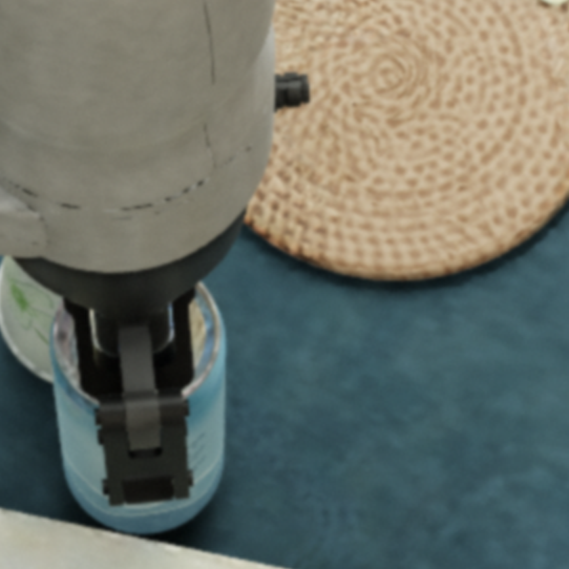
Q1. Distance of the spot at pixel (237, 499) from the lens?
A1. Roughly 1.31 m from the viewpoint.

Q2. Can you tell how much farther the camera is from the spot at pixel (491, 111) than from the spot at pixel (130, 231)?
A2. Something like 0.38 m.

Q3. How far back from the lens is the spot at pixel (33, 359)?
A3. It's about 1.32 m away.

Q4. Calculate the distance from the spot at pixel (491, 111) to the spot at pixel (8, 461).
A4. The distance is about 0.22 m.

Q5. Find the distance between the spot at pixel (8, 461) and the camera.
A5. That's 1.32 m.

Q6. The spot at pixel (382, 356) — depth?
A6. The spot at pixel (382, 356) sits about 1.33 m away.

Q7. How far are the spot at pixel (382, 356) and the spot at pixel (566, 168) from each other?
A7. The distance is about 0.10 m.

